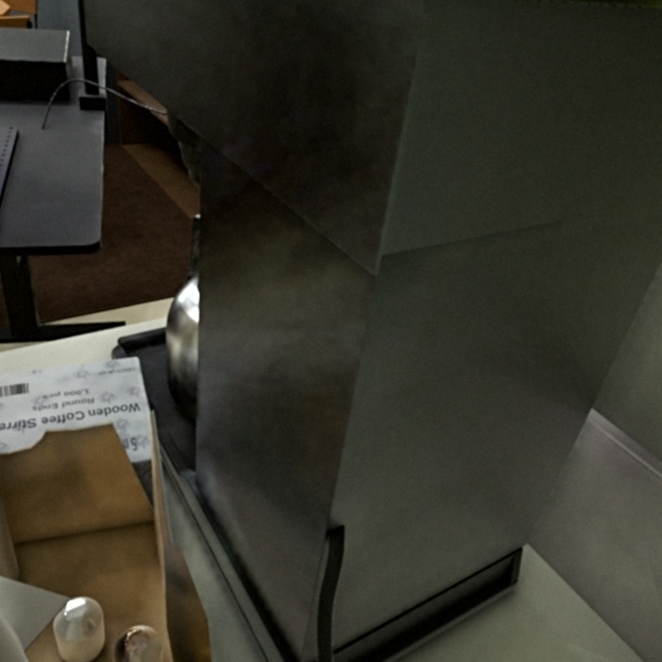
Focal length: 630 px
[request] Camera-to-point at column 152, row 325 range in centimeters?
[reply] About 77.9 cm.
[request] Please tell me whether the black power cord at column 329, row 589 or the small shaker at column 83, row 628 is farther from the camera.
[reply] The small shaker.
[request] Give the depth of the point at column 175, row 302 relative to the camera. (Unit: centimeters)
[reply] About 61.5 cm.
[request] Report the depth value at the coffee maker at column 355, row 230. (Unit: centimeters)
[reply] About 24.9 cm.
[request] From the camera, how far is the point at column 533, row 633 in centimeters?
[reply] About 50.5 cm.
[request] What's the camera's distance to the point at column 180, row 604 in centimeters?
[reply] About 35.1 cm.
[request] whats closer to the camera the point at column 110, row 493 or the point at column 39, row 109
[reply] The point at column 110, row 493.
